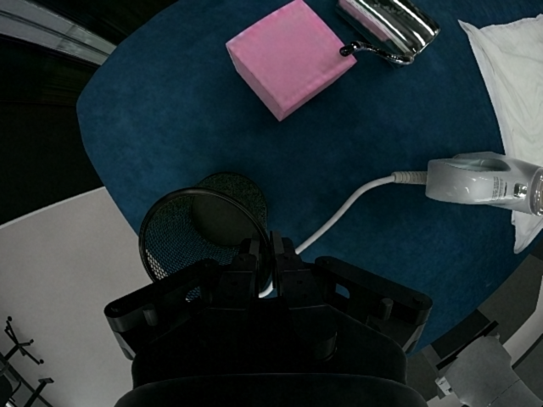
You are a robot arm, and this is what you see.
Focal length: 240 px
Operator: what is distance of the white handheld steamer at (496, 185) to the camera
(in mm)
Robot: 148
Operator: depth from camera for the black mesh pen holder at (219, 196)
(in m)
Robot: 0.128
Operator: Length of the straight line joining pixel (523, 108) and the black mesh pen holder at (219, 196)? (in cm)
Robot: 46.3
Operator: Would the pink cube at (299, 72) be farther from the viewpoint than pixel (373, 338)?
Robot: Yes
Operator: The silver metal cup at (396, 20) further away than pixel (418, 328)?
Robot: Yes
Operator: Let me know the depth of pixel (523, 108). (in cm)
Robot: 21.0
